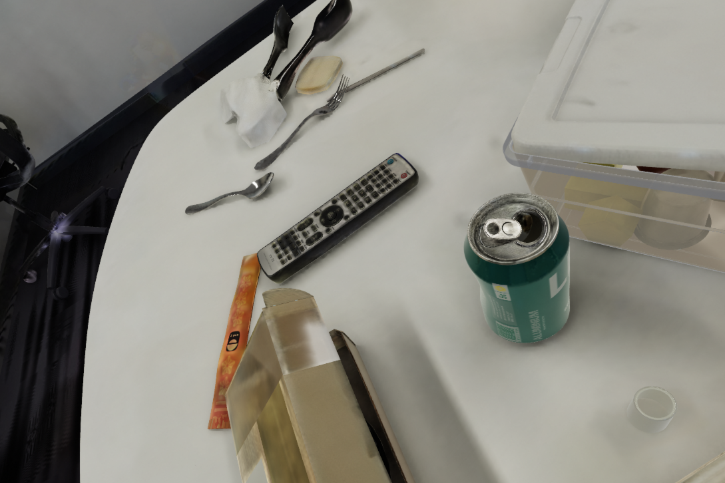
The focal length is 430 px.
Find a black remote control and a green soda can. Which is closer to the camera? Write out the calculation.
Black remote control: at (397, 179), depth ≈ 47.2 cm
Green soda can: at (502, 241), depth ≈ 27.1 cm
Compare the depths: 27.1 < 47.2
Closer to the camera: green soda can
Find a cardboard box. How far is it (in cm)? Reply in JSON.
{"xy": [297, 389], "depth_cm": 28.6}
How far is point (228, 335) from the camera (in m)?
0.495
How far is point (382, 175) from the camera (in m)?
0.482
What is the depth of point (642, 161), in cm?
26.3
